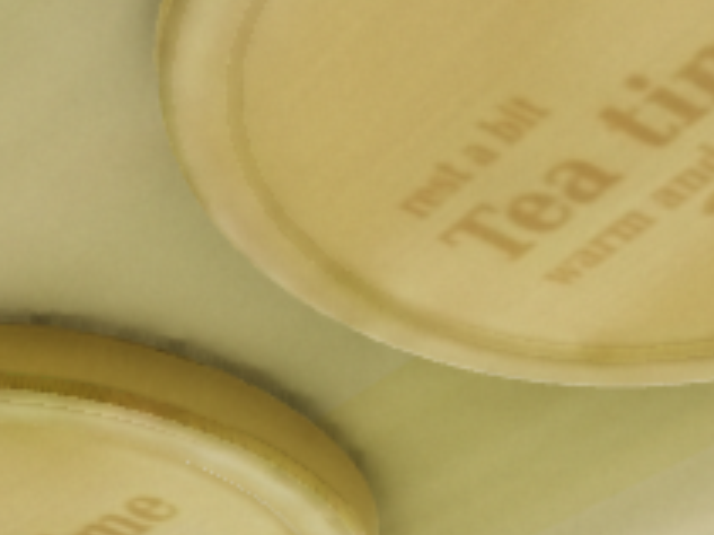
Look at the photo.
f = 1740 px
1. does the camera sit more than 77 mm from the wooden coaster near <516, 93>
Yep
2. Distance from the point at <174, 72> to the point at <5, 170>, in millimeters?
33 mm
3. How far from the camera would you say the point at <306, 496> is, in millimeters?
192 mm
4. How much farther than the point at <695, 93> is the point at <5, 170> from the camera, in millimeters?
30 mm
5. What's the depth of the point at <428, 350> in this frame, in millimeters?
168 mm
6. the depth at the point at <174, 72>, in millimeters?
140 mm
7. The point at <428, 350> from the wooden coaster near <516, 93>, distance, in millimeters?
37 mm
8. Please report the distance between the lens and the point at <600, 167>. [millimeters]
145 mm
